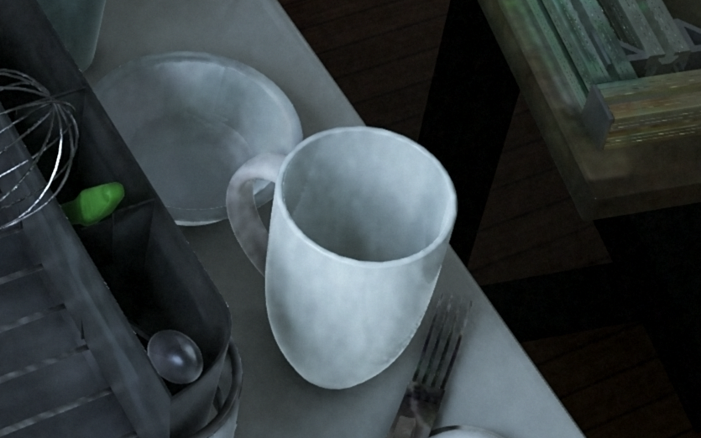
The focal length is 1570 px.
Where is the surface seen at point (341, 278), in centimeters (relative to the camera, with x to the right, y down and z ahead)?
(-0.5, 3.0, 79.4)

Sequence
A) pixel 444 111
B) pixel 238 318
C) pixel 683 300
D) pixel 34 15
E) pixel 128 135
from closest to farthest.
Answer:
pixel 34 15
pixel 238 318
pixel 128 135
pixel 444 111
pixel 683 300

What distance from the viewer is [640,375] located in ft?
6.80

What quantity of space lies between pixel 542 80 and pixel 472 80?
22.8cm

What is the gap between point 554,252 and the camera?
2.18 metres

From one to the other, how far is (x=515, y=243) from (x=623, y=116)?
978mm

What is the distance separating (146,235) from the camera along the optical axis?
2.626 ft

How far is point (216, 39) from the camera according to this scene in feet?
3.54

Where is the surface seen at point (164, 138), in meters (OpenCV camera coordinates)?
(-0.120, -0.052, 1.010)

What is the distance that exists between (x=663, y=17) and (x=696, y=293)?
649 millimetres

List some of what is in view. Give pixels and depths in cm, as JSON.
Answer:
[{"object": "metal spoon", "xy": [168, 361], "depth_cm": 70.2}, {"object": "green utensil", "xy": [94, 198], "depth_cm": 75.1}, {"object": "fork", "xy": [416, 407], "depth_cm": 90.7}, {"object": "white mug", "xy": [369, 290], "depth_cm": 79.9}]

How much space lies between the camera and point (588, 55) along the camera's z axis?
1.25 meters

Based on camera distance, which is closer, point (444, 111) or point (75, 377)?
point (75, 377)

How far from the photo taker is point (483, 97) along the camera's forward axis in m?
1.52

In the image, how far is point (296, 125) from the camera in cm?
98.1

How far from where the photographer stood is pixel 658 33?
129.1cm

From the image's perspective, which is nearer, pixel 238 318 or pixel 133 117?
pixel 238 318

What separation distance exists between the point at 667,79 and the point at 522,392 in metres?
0.41
